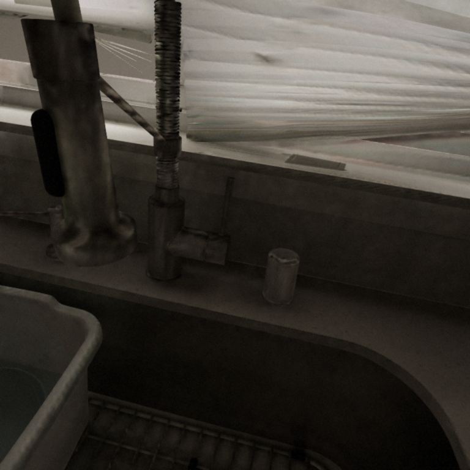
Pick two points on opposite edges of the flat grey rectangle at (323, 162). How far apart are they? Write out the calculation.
True span ≈ 7.9 cm
Endpoints: (288, 158), (345, 165)
Span in pixels = sqrt((345 - 288)^2 + (165 - 158)^2) = 57 px
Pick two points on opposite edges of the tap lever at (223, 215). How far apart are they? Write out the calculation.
True span ≈ 11.5 cm
Endpoints: (214, 263), (231, 177)
Span in pixels = sqrt((231 - 214)^2 + (263 - 177)^2) = 88 px
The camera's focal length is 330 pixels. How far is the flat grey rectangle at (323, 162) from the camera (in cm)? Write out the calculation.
Depth = focal length * true span / span in pixels = 330 * 7.9 / 57 = 45.7 cm
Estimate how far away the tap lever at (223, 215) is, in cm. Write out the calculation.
Depth = focal length * true span / span in pixels = 330 * 11.5 / 88 = 43.1 cm
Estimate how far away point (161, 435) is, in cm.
51.5
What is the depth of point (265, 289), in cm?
45.4
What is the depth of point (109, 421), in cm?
52.5
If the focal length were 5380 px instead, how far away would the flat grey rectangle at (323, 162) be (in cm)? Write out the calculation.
Depth = focal length * true span / span in pixels = 5380 * 7.9 / 57 = 745.6 cm
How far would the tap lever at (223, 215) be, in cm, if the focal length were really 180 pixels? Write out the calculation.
Depth = focal length * true span / span in pixels = 180 * 11.5 / 88 = 23.5 cm
